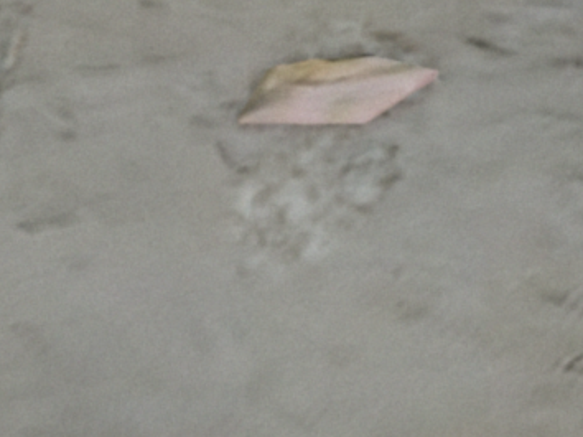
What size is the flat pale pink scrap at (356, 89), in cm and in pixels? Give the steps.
True size ≈ 8.4 cm
Endpoints: (255, 89), (418, 89)
Size in pixels = 418 - 255 = 163 px
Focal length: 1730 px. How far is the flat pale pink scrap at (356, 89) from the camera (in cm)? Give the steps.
Depth = focal length · true size / size in pixels = 1730 · 8.4 / 163 = 89.2 cm
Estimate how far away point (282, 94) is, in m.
0.889
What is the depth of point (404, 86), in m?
0.896
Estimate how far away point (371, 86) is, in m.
0.895
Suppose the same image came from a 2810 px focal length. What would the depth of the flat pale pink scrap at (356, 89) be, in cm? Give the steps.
Depth = focal length · true size / size in pixels = 2810 · 8.4 / 163 = 144.8 cm
